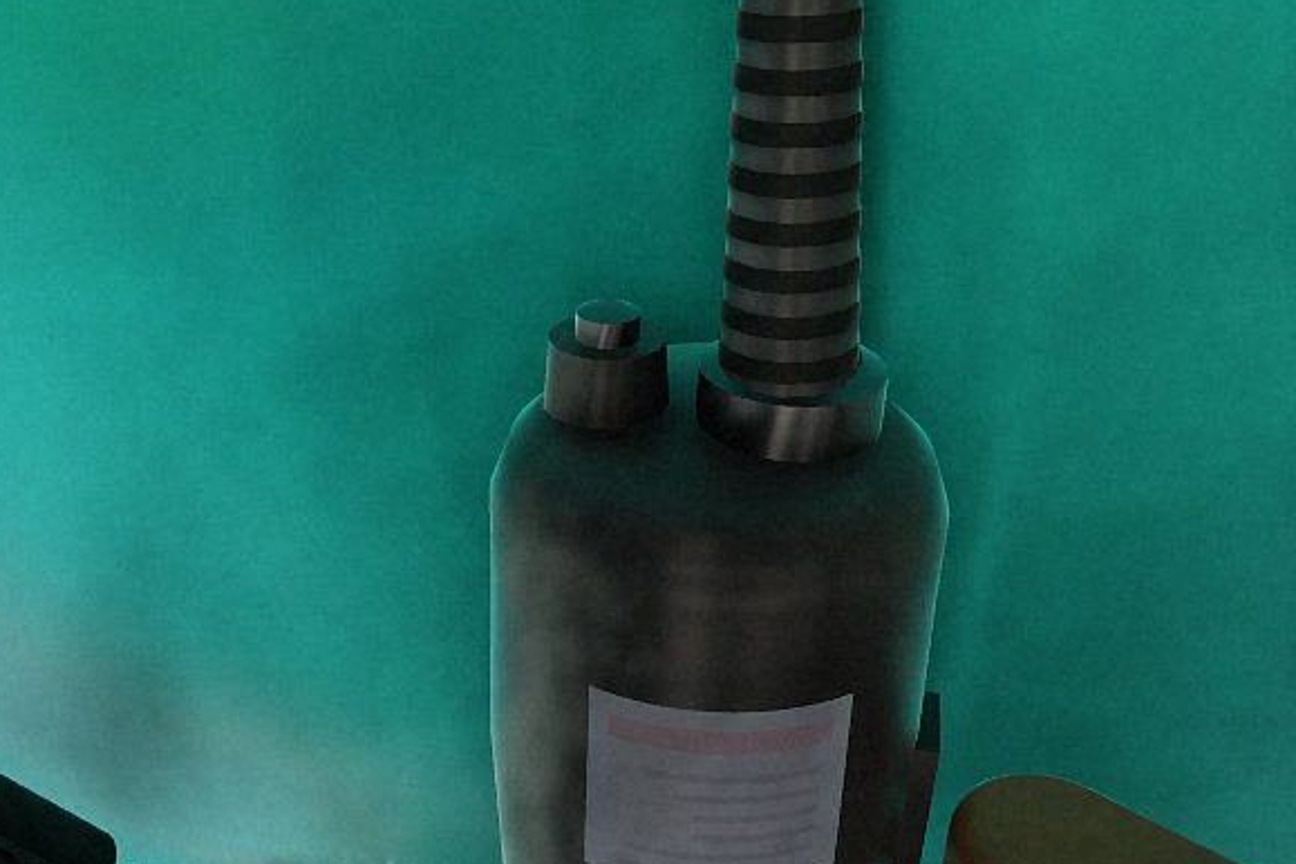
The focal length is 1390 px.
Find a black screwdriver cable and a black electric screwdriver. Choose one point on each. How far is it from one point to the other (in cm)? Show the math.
Black screwdriver cable: at (780, 39), depth ≈ 8.7 cm
Black electric screwdriver: at (634, 753), depth ≈ 10.1 cm
Difference in the image plane ≈ 4.8 cm
Depth difference = 10.1 - 8.7 = 1.4 cm
Straight-line distance = √(difference in the image plane² + depth difference²) = √(4.8² + 1.4²) = 5.0 cm
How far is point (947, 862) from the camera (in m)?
0.114
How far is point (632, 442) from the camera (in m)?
0.102
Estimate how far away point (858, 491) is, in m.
0.097
